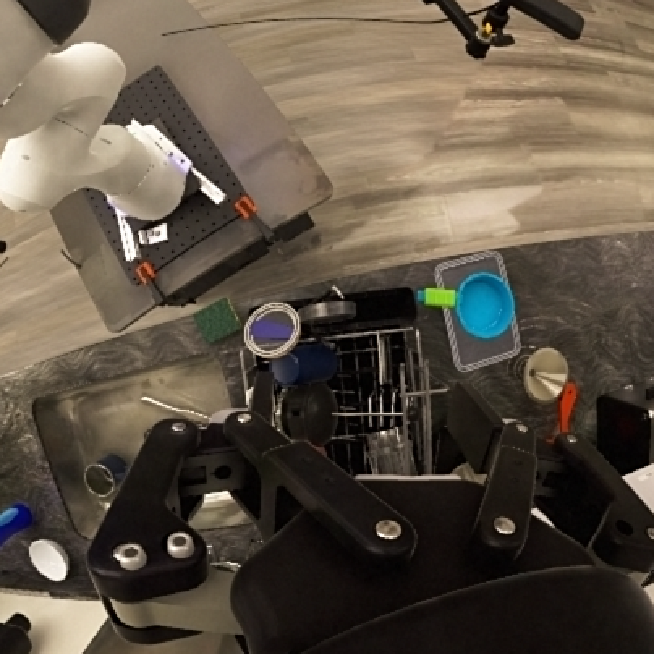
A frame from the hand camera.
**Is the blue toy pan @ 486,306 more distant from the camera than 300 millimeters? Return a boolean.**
true

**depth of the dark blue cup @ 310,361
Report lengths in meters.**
The depth is 0.622 meters.

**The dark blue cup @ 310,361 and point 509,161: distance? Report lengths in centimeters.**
Looks like 149.5 centimeters.

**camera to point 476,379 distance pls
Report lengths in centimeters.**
79.5 centimeters.

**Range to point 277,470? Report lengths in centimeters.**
Roughly 8.7 centimeters.

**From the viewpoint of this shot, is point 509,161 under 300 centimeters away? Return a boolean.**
true

